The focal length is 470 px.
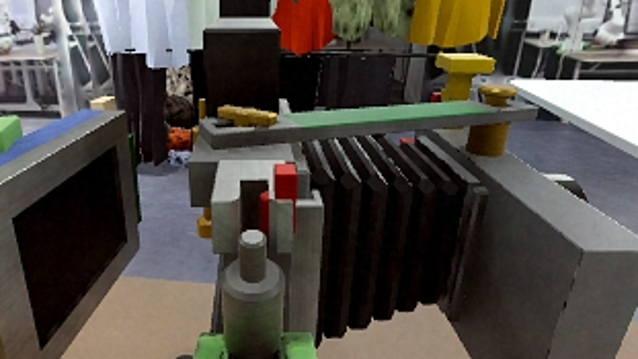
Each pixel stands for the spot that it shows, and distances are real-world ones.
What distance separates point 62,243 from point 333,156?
0.290 feet

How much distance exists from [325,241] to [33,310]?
8.5cm

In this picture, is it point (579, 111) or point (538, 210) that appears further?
point (579, 111)

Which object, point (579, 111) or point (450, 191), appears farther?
point (579, 111)

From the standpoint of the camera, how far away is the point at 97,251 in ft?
0.531

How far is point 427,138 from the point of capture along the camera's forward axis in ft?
0.602

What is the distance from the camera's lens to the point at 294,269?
11.8cm

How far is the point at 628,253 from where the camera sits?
0.104 meters

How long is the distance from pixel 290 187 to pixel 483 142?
0.090 metres

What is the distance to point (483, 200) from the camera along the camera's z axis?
14.0 cm

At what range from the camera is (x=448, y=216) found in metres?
0.146

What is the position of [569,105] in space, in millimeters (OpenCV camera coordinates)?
(518, -153, 1082)

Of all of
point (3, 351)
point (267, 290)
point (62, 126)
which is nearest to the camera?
point (267, 290)

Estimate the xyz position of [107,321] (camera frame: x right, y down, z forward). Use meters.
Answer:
(-0.157, 0.106, 0.329)

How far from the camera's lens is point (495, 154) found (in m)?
0.155

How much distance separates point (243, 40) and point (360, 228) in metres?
0.063

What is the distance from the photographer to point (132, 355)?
299 millimetres
